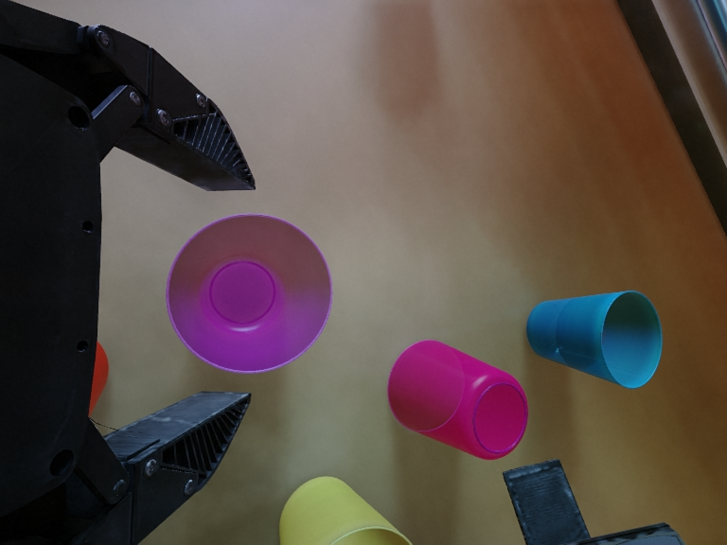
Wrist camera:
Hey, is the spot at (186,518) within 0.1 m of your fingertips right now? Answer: No.
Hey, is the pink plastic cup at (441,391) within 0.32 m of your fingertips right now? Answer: Yes.
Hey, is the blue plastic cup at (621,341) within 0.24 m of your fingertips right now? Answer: No.
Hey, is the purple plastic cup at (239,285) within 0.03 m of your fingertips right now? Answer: No.
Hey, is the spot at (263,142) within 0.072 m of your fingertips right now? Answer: No.
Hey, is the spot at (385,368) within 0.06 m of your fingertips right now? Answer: No.
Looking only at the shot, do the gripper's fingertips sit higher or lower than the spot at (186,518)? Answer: Higher.
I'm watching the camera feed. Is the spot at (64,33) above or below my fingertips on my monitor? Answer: Above.
